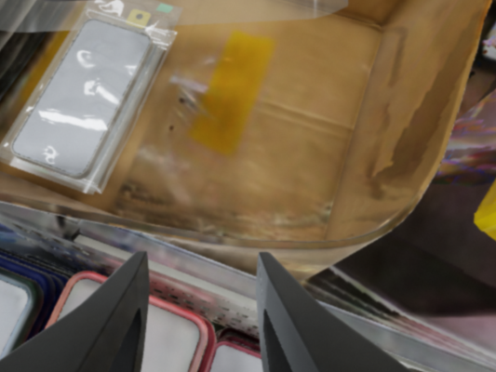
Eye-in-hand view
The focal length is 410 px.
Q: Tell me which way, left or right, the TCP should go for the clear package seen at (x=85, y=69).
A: left
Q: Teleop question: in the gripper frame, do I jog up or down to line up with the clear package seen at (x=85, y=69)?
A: down
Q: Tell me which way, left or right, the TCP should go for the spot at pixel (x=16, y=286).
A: left
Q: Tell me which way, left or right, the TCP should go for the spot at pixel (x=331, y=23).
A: right
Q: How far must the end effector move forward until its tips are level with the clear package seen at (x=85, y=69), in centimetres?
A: 29.1
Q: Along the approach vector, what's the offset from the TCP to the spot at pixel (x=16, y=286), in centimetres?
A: 7.1
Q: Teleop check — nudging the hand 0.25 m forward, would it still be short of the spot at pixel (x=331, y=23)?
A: yep
